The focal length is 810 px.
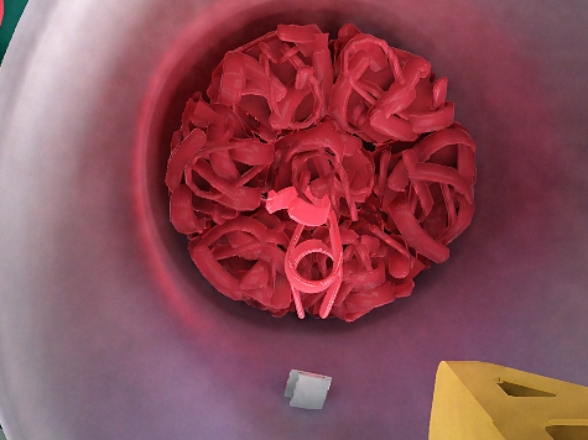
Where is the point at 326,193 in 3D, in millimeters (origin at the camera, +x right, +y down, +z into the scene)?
(13, -11, 341)

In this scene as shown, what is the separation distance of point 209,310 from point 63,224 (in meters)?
0.194

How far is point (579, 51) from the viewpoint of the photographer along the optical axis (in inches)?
10.59

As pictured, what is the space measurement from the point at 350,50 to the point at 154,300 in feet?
0.438

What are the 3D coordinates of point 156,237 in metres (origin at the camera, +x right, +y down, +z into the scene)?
(-0.062, 0.008, 0.364)

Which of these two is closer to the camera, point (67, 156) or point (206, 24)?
point (67, 156)

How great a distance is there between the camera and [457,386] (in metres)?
0.088

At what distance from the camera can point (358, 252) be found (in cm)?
34.7

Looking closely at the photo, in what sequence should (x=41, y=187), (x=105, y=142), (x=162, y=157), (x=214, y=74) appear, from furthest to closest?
(x=162, y=157), (x=214, y=74), (x=105, y=142), (x=41, y=187)

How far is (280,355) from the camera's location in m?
0.356

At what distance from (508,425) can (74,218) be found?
0.462 ft

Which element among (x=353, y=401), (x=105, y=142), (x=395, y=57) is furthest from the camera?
(x=395, y=57)

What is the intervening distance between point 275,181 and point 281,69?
50 mm

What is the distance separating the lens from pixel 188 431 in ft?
0.748

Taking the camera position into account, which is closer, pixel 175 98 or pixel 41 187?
pixel 41 187

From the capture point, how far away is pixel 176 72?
1.216 feet

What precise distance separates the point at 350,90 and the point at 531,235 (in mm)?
94

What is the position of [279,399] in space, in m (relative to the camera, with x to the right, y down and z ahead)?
(-0.006, 0.068, 0.306)

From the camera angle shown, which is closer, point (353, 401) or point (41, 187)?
point (41, 187)

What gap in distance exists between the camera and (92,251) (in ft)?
0.706

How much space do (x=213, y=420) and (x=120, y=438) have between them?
70mm

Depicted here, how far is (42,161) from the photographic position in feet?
0.514

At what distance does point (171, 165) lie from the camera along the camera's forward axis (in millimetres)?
342
